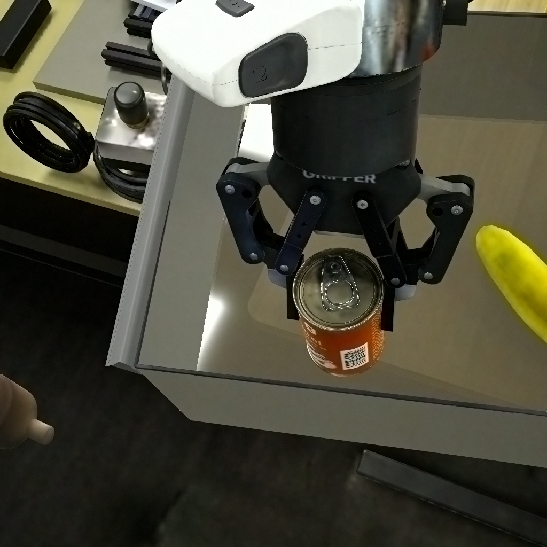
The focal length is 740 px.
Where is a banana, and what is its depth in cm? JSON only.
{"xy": [530, 278], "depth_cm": 49.9}
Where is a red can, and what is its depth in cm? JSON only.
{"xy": [320, 295], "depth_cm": 43.6}
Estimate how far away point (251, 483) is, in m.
1.521
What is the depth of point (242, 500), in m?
1.508
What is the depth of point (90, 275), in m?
1.658
